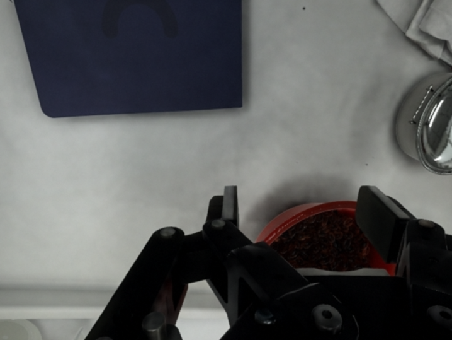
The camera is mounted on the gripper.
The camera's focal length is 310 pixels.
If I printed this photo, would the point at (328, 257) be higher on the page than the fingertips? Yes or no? No.
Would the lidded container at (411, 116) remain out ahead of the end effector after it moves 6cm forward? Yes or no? Yes.
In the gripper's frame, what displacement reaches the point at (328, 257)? Right by 6.6cm, down by 12.2cm and forward by 11.3cm.
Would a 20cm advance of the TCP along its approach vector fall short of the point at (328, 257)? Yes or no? No.
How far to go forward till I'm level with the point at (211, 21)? Roughly 9.5cm.
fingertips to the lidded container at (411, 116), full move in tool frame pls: Right by 13.2cm, up by 1.8cm and forward by 13.7cm.
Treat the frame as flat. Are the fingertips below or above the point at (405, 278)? Above.
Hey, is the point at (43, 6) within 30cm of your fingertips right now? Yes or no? Yes.
